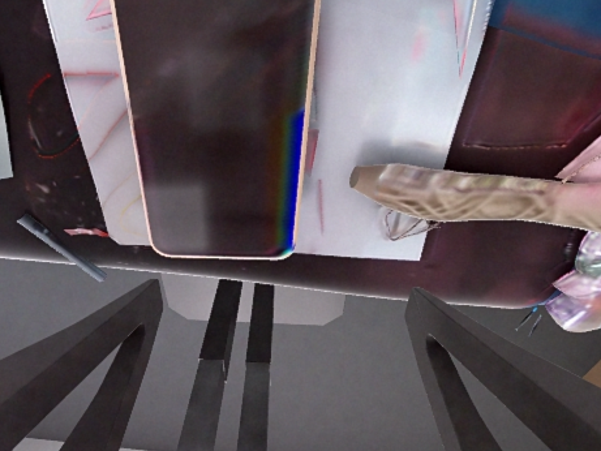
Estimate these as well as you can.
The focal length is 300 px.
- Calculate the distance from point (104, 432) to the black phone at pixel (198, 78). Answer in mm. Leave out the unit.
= 116
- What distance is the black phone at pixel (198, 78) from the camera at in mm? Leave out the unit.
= 109
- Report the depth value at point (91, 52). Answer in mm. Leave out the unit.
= 130
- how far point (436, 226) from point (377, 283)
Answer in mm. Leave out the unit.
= 59
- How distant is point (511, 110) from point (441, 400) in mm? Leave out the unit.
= 148
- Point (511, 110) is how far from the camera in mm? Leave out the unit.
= 165
